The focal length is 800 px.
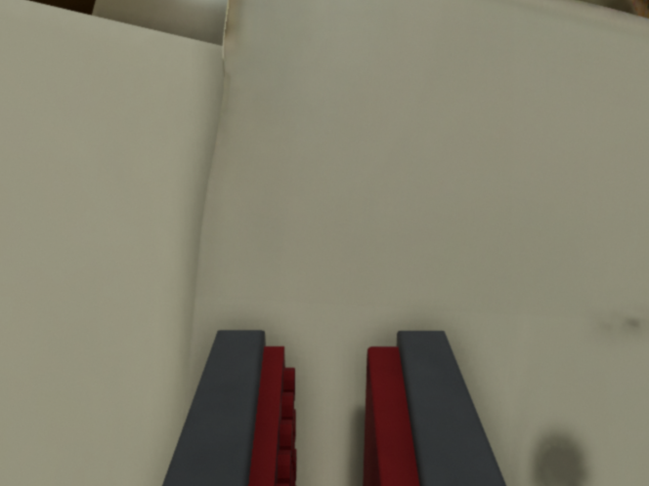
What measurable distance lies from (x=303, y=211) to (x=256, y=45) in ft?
0.065

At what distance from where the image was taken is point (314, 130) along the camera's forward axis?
0.093m

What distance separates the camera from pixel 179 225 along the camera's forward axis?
3.84 inches

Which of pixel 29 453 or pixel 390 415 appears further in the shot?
pixel 29 453

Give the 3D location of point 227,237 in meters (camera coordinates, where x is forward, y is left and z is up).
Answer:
(0.093, 0.011, 0.001)

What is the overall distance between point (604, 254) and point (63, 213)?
6.5 cm

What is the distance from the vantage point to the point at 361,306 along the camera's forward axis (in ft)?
0.302

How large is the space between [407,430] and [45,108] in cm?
6.4

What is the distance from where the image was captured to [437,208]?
0.307 feet

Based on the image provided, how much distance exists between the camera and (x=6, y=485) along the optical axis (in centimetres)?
9.0

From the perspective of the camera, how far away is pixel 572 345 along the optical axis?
0.091m

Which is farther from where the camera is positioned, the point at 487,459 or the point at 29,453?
the point at 29,453

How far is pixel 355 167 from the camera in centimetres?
9.4

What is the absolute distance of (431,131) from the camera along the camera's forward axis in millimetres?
95

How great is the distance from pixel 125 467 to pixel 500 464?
42mm

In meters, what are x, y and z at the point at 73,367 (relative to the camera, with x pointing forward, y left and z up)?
(0.093, 0.029, -0.015)

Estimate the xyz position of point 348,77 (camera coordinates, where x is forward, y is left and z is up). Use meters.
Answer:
(0.094, -0.003, 0.020)

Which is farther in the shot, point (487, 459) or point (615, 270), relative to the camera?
point (615, 270)

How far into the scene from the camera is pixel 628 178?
9.4cm

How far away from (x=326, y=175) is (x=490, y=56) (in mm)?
25

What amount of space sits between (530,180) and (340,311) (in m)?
0.027
